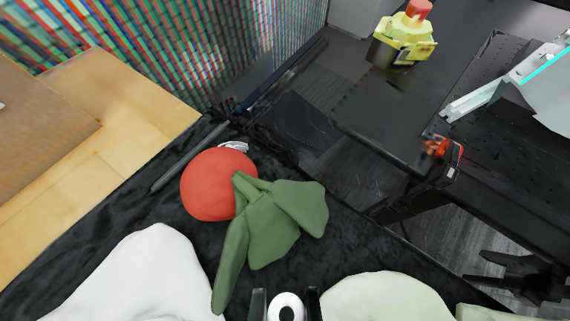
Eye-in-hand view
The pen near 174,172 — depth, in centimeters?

24.0 centimeters

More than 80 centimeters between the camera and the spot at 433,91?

No

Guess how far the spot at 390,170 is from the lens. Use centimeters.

123.9 centimeters

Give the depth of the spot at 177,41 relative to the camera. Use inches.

28.7 inches

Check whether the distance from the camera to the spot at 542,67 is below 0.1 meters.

No

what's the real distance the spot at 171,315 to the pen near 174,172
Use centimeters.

14.8 centimeters

